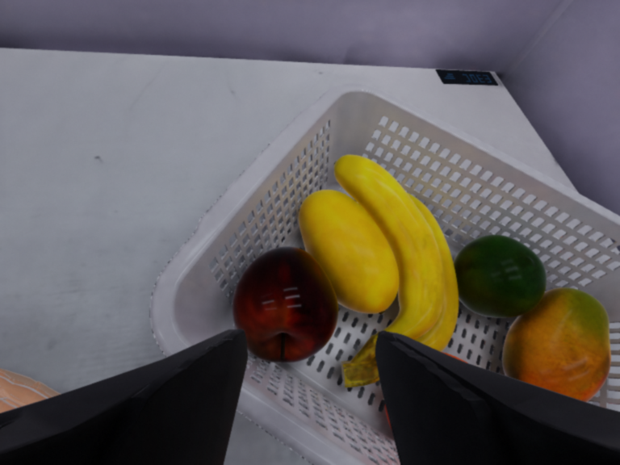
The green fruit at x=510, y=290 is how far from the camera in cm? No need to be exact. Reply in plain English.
About 25 cm from the camera.

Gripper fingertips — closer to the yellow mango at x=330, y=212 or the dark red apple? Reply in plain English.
That would be the dark red apple.

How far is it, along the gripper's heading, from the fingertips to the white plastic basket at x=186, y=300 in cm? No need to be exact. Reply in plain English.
6 cm.

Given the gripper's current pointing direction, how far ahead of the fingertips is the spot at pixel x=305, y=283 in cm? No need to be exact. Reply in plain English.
9 cm in the pointing direction.

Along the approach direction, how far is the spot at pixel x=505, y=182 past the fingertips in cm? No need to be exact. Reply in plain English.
Estimated 19 cm.

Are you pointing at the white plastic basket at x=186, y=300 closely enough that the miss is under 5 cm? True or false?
False.

